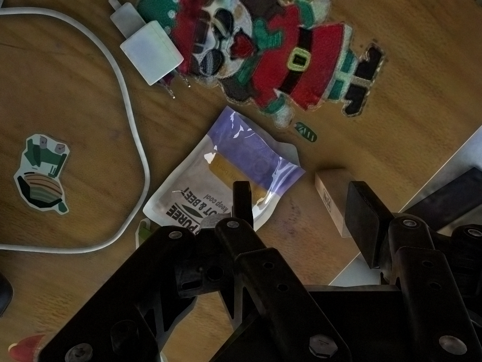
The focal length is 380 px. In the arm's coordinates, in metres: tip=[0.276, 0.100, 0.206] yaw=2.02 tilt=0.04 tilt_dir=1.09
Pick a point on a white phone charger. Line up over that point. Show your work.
White phone charger: pixel (154, 45)
Where the gripper would land: (267, 126)
Error right in the picture ≈ -0.074 m
Error up in the picture ≈ 0.059 m
Picture right, in the arm's axes = (cos(yaw), sin(yaw)) = (cos(2.02), sin(2.02)) = (-0.434, 0.901)
Picture up, in the arm's axes = (-sin(yaw), cos(yaw)) = (-0.901, -0.434)
Move = error right × picture right + error up × picture up = -0.074 × (-0.434, 0.901) + 0.059 × (-0.901, -0.434) = (-0.021, -0.092) m
Goal = tip + move = (0.276, 0.100) + (-0.021, -0.092) = (0.255, 0.008) m
Distance to move = √((-0.021)² + (-0.092)²) = 0.094 m
Already lined up (within 0.02 m)? 0.094 ≥ 0.02, so no
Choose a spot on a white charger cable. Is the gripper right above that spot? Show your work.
White charger cable: pixel (2, 247)
Where the gripper would land: (267, 126)
Error right in the picture ≈ -0.190 m
Error up in the picture ≈ -0.076 m
Picture right, in the arm's axes = (cos(yaw), sin(yaw)) = (cos(2.02), sin(2.02)) = (-0.434, 0.901)
Picture up, in the arm's axes = (-sin(yaw), cos(yaw)) = (-0.901, -0.434)
Move = error right × picture right + error up × picture up = -0.190 × (-0.434, 0.901) + (-0.076) × (-0.901, -0.434) = (0.151, -0.138) m
Goal = tip + move = (0.276, 0.100) + (0.151, -0.138) = (0.427, -0.038) m
Distance to move = √(0.151² + (-0.138)²) = 0.205 m
Lined up (within 0.02 m)? 0.205 ≥ 0.02, so no
